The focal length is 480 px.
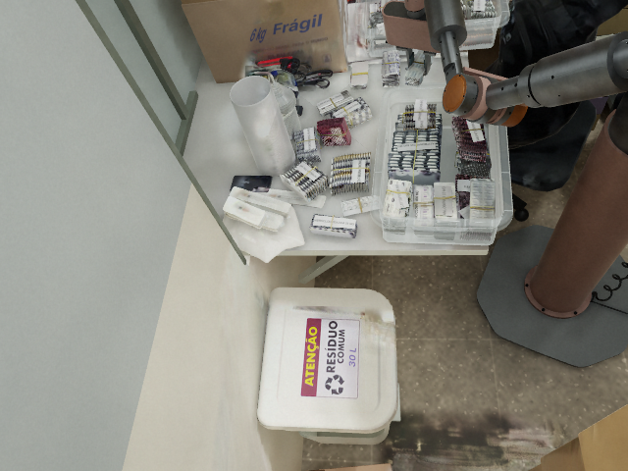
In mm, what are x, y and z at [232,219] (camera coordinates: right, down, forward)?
(-187, -37, 1103)

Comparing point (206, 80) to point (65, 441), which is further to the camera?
point (206, 80)

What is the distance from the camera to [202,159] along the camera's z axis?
1.25 meters

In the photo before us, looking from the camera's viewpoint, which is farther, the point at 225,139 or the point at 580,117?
the point at 580,117

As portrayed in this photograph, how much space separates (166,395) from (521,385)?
1249 mm

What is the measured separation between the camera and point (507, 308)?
1668 mm

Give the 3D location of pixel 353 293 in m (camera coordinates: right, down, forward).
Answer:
(0.101, 0.148, 1.230)

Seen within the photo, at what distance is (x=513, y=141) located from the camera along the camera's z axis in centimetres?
141.0

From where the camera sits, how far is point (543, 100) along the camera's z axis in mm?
638

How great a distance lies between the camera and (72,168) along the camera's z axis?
1.689 feet

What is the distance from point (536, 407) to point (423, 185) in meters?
0.95

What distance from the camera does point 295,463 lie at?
1.47 metres

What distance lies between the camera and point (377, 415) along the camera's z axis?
107.6 cm

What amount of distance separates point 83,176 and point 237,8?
0.81m

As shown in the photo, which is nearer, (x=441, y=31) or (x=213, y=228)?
(x=441, y=31)

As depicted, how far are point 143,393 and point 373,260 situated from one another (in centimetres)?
132.0

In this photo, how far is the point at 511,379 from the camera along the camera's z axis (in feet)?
5.13
